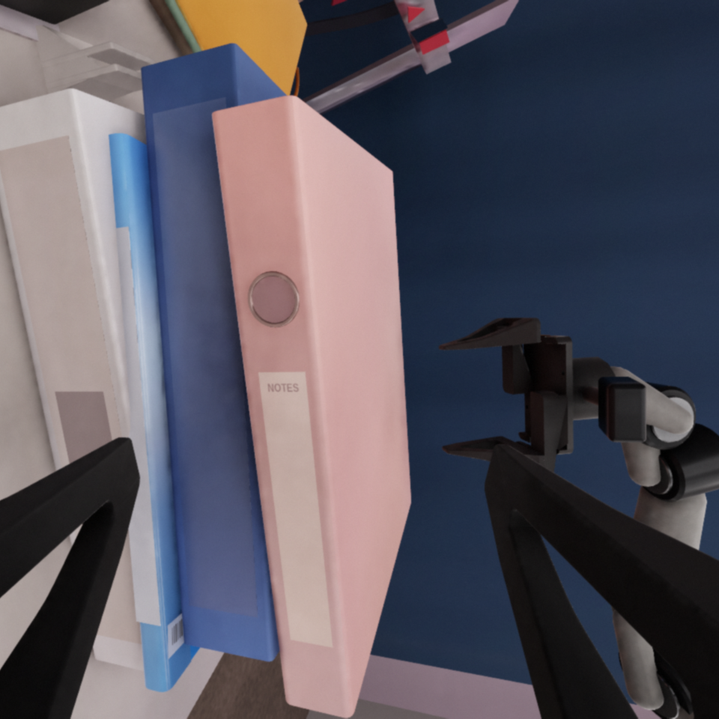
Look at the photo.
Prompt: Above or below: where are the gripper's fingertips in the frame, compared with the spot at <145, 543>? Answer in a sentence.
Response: The gripper's fingertips appear above the spot at <145, 543> in the frame.

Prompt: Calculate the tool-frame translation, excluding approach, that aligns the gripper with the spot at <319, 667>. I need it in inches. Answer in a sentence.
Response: Aligning the claw with the spot at <319, 667> in the gripper's frame takes 0.1 in to the right and 7.7 in down.

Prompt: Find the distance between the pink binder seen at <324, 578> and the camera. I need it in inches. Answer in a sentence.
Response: Its depth is about 9.7 in.

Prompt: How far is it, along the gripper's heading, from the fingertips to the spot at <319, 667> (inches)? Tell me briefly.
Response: 2.1 in.

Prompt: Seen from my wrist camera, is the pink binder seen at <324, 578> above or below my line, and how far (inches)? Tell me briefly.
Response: Approximately 5.6 in down.

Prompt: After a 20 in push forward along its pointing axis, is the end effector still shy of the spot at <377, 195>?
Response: nope

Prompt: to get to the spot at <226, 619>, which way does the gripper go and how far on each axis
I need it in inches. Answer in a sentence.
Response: Move 1.9 in to the left, 7.2 in down and 2.8 in forward.

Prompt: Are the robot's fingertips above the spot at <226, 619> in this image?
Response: Yep.

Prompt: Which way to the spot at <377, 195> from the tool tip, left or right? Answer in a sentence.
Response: Pretty sure it's right.

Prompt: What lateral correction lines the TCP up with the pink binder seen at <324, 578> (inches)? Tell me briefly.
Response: 0.2 in to the right or so.

